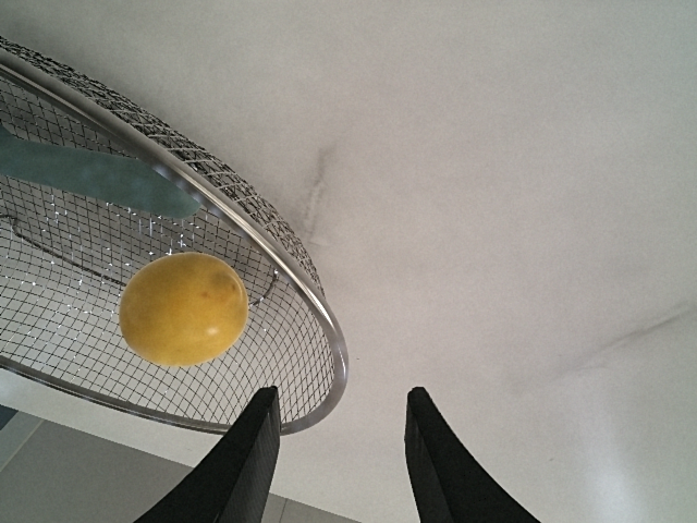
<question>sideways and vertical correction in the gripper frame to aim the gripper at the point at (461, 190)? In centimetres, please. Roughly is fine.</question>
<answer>5 cm to the right, then 7 cm up.</answer>
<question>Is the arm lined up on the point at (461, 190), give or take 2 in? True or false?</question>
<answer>False.</answer>
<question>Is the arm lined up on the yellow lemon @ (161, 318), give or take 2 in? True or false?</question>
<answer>False.</answer>
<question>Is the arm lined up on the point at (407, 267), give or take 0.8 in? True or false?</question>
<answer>False.</answer>
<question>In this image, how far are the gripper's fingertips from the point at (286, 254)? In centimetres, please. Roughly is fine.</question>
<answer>6 cm.</answer>
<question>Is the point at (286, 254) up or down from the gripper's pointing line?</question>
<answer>Up.</answer>
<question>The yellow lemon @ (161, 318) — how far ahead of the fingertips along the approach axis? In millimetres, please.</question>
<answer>42 mm.</answer>
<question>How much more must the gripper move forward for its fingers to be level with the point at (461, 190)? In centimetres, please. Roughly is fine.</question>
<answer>6 cm.</answer>
